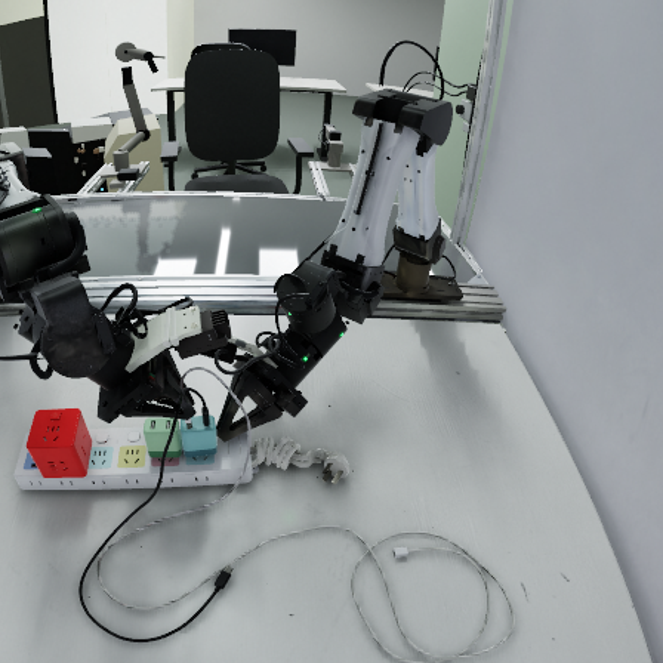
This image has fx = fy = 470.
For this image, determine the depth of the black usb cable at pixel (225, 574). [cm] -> 43.4
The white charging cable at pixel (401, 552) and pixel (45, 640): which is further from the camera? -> white charging cable at pixel (401, 552)
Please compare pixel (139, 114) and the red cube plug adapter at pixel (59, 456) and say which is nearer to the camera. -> red cube plug adapter at pixel (59, 456)
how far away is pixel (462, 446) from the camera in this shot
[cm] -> 62.9
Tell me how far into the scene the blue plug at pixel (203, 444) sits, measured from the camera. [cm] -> 51.8
